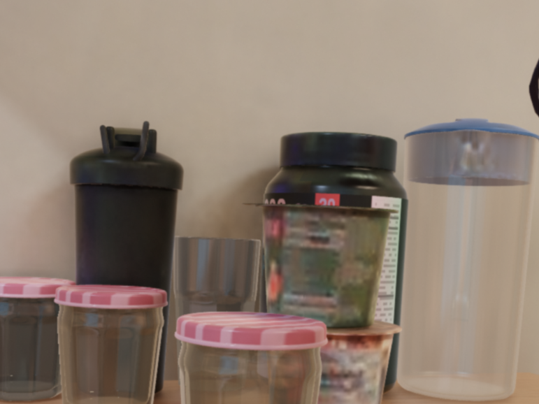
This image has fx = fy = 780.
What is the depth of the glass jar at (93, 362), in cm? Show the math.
Actual span ≈ 7.3 cm
Edges: (59, 361), (157, 364)
Apparent span = √((157 − 59)² + (364 − 361)²) = 98 px
Depth = focal length × actual span ÷ apparent span = 780 × 7.3 ÷ 98 = 58.1 cm
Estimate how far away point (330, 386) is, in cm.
50.4
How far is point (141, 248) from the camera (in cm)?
63.5
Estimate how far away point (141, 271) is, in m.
0.638
